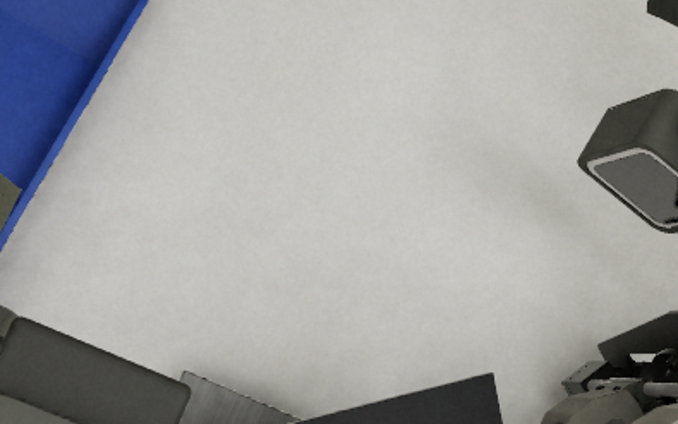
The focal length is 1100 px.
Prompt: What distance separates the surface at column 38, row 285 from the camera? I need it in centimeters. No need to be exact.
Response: 42

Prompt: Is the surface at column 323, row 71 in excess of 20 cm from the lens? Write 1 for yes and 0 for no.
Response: 1

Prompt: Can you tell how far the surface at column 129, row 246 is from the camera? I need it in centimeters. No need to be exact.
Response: 43

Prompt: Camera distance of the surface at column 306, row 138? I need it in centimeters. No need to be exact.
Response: 46

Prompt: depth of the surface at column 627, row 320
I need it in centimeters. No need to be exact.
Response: 50

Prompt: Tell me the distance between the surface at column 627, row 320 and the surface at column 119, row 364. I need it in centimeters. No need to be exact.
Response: 32

